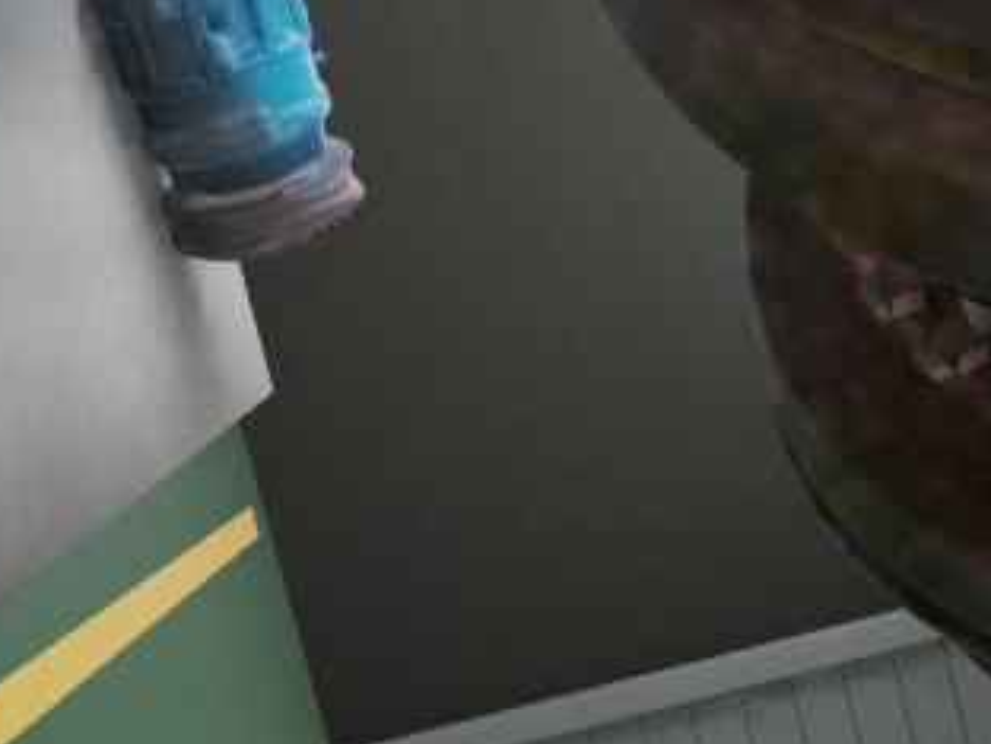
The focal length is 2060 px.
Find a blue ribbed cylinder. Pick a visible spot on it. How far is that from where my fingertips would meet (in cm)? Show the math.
Where the fingertips would meet: at (452, 568), depth ≈ 10.0 cm
Blue ribbed cylinder: at (246, 71), depth ≈ 123.1 cm
Ahead = object depth - fingertip depth = 123.1 - 10.0 = 113.1 cm
Right of the fingertips ≈ -10.0 cm
Down from the fingertips ≈ -19.2 cm
Total distance = √(ahead² + right² + down²) = √(113.1² + (-10.0)² + (-19.2)²) = 115.2 cm
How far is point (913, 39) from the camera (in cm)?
8.9
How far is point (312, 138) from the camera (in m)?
1.283
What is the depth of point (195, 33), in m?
1.215
